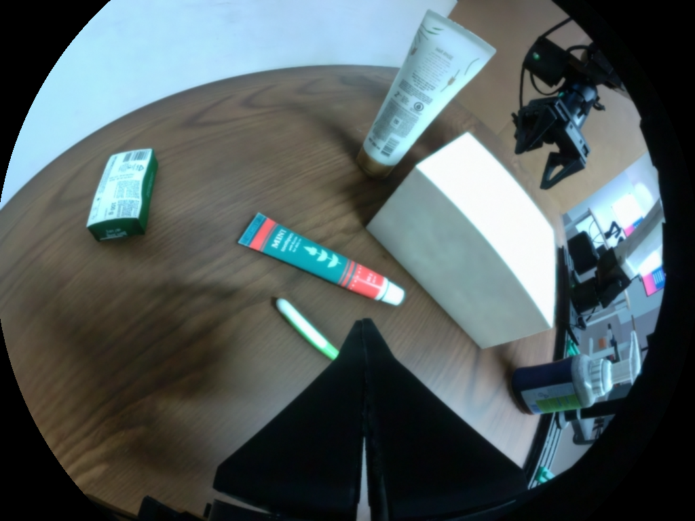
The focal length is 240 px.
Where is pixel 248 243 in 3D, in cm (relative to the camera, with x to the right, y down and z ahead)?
(-8.0, -1.4, 18.5)

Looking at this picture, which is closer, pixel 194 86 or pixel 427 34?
pixel 427 34

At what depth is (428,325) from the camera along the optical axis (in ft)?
0.734

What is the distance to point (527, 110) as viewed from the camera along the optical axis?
0.221 m

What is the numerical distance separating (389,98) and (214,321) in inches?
10.34

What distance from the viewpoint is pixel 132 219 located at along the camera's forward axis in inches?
5.40

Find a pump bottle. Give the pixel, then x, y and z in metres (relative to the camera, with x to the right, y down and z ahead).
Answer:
(533, 397), at (0.218, 0.162, 0.194)

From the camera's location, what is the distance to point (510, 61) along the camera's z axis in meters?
0.493

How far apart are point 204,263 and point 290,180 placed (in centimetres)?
12.4

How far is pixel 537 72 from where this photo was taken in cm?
20.3

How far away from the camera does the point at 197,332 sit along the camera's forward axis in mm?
148

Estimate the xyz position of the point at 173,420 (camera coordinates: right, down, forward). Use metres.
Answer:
(-0.122, 0.112, 0.112)

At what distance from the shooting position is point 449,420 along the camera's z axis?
3.4 cm

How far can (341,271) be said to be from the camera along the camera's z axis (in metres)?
0.193

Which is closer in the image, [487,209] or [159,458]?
[159,458]

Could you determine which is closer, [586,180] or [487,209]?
[487,209]

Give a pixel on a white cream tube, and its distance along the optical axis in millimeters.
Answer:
[428,78], 176 millimeters

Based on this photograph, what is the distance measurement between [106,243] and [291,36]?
1.465 feet

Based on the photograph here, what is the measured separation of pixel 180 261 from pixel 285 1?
431 mm
